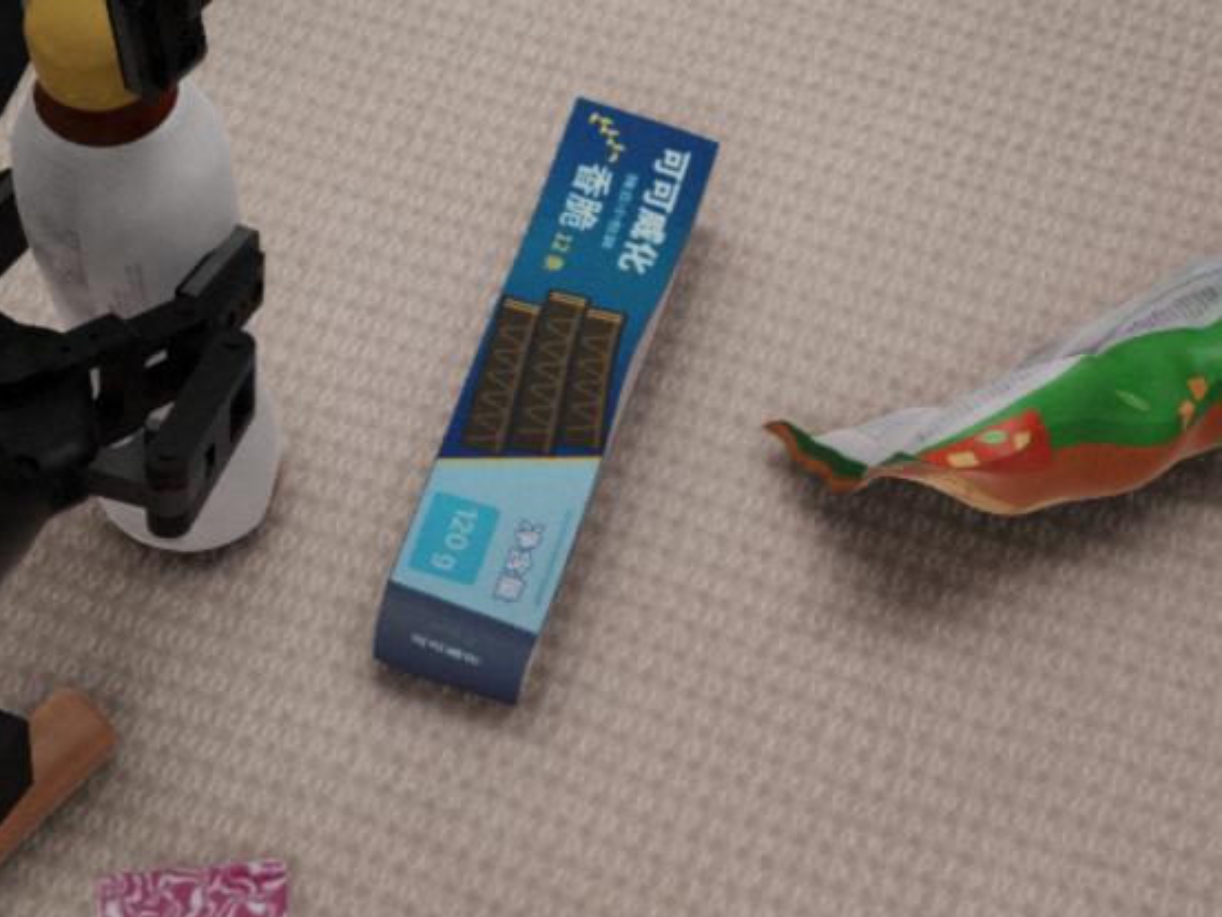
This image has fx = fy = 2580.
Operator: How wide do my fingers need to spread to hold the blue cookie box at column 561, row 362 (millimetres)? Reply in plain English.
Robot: 50 millimetres or so.
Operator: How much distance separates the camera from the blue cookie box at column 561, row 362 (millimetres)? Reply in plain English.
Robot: Around 815 millimetres.
